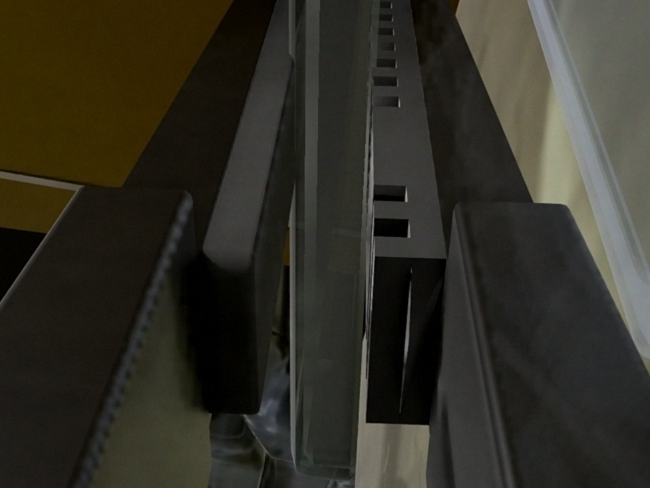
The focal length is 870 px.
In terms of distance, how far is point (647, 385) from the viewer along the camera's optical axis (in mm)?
32

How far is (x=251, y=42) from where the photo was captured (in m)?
0.07

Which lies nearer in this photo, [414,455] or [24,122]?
[414,455]

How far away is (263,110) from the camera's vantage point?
0.06 metres

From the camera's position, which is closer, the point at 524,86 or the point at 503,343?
the point at 503,343

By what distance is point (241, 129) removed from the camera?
2.34 inches

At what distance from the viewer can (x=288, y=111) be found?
0.217 feet

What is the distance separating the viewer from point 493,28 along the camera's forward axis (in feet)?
1.85

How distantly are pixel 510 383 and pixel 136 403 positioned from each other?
14mm

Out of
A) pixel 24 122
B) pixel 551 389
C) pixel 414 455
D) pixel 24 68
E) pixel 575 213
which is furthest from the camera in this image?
pixel 24 122

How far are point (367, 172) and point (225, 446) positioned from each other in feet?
4.31

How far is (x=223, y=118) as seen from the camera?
60mm

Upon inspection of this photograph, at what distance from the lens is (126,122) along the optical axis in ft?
3.10

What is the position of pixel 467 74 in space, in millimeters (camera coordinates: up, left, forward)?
(13, -11, 68)

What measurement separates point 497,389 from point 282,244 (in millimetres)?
35

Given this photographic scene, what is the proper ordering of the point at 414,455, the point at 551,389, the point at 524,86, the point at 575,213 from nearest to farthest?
1. the point at 551,389
2. the point at 575,213
3. the point at 524,86
4. the point at 414,455

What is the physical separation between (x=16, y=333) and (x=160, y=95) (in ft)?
2.98

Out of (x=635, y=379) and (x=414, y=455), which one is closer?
(x=635, y=379)

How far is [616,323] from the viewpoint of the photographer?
0.114ft

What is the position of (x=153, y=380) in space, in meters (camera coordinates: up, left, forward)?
(-0.006, 0.007, 0.037)

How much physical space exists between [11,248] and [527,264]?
1767 millimetres

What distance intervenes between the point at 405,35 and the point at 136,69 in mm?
852

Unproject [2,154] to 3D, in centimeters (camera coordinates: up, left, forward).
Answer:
(10.2, 36.9, 99.9)
